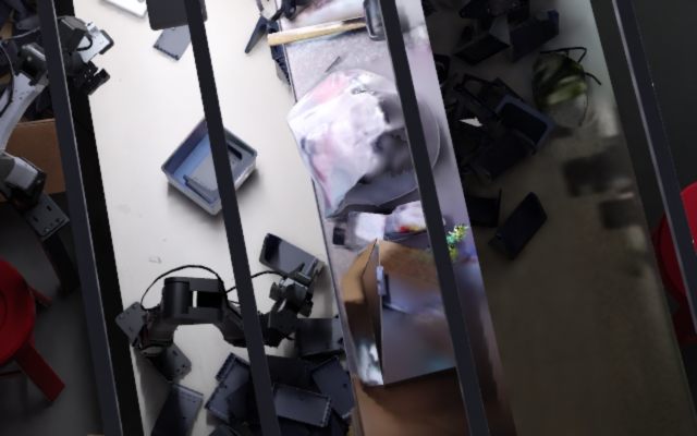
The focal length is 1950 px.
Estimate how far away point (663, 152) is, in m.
3.276
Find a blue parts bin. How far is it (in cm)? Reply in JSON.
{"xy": [191, 154], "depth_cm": 460.4}
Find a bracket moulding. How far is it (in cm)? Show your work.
Position in the image: (489, 159)
Endpoints: (477, 173), (526, 136)
Size in the image = sqrt((526 - 477)^2 + (173 - 136)^2) = 61 px
Actual size ≈ 14.3 cm
Distance = focal length * actual size / size in the image = 1950 * 14.3 / 61 = 457.1 cm
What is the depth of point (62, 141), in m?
3.280
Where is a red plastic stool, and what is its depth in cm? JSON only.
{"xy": [17, 325], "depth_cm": 478.4}
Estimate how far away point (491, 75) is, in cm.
466.7
